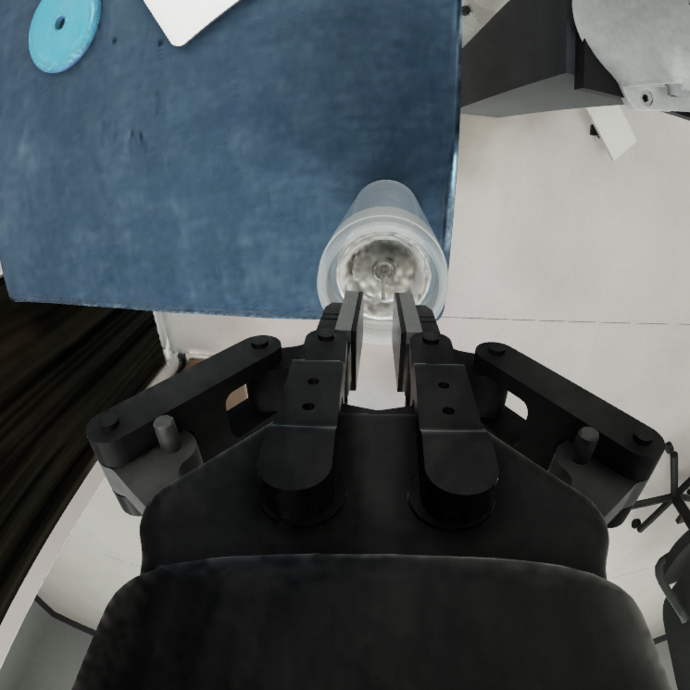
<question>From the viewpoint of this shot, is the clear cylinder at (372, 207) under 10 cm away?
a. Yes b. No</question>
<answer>b</answer>
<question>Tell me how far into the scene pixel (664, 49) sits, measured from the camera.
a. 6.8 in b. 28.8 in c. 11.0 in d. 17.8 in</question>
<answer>a</answer>
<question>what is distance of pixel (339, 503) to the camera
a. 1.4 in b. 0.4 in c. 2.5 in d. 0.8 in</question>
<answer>c</answer>
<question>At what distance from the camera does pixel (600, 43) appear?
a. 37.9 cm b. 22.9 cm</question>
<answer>b</answer>
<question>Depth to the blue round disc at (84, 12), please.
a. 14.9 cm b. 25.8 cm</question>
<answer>b</answer>
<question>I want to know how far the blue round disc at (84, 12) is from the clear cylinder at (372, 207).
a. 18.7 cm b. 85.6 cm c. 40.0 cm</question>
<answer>c</answer>
